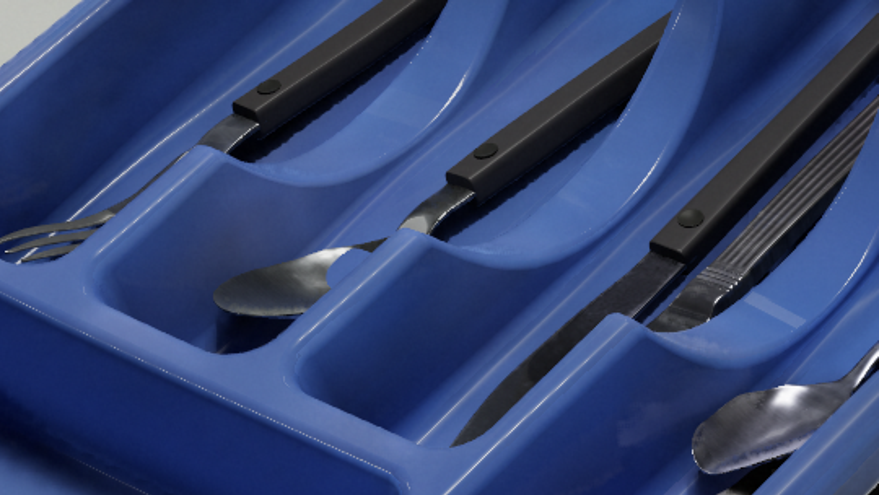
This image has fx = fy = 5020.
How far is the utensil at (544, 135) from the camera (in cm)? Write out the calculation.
True span: about 1.3 cm
Edge pixels: (527, 110), (555, 151)
Apparent span = sqrt((555 - 527)^2 + (151 - 110)^2) = 50 px
Distance = focal length * true span / apparent span = 5020 * 1.3 / 50 = 130.5 cm
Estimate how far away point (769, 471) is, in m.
1.20
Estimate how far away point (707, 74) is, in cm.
128.8
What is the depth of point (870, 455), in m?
1.15
